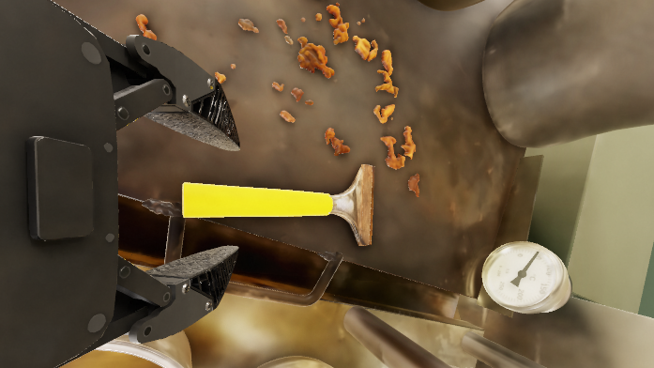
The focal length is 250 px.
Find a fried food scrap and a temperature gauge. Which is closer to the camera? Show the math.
Fried food scrap: pixel (311, 54), depth ~ 26.9 cm
Temperature gauge: pixel (537, 269), depth ~ 31.6 cm
Comparison: 26.9 < 31.6
Closer: fried food scrap
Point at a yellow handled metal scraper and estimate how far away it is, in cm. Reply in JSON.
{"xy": [201, 197], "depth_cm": 20.4}
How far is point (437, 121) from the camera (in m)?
0.363
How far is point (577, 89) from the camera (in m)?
0.314
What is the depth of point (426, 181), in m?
0.361
